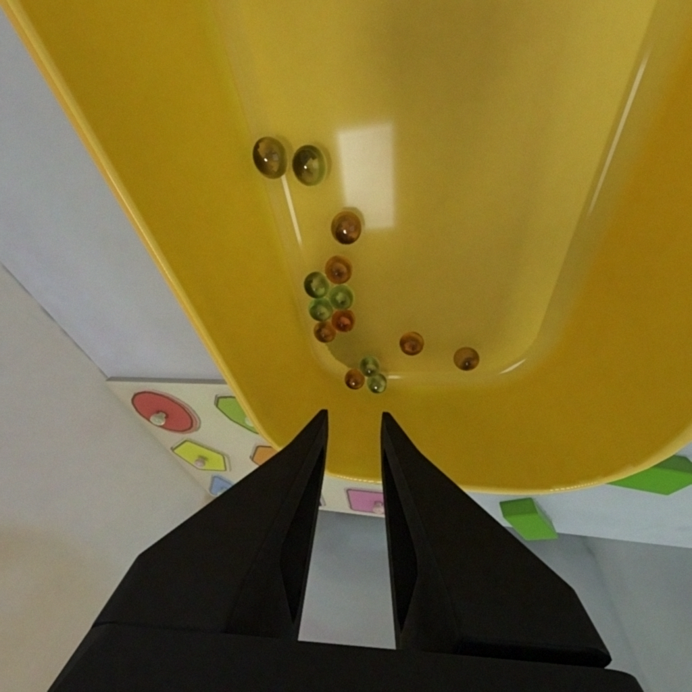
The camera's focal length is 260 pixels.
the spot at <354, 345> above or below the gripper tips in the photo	above
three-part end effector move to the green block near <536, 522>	right: 16.5 cm, then down: 16.5 cm, then forward: 5.8 cm
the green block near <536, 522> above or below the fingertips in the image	below
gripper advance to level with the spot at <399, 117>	3.1 cm
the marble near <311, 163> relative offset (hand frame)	left: 1.7 cm, then up: 9.7 cm, then forward: 2.3 cm
